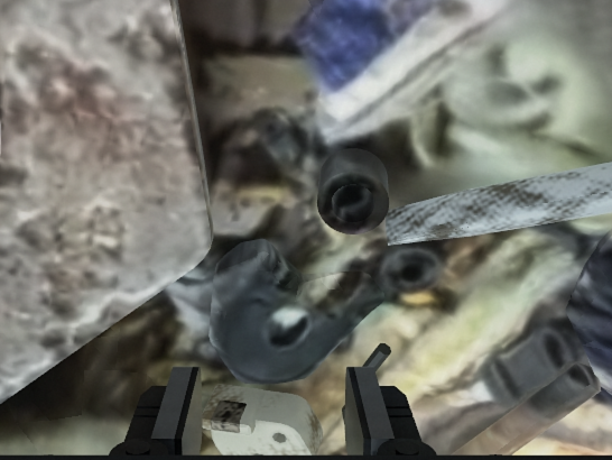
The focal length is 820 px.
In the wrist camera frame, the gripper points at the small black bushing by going up.
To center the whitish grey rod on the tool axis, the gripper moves 91 millimetres to the right and 34 millimetres up.
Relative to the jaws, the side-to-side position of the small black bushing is 30 millimetres to the right.
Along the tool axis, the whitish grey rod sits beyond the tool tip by 73 millimetres.
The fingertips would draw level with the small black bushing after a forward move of 91 millimetres.
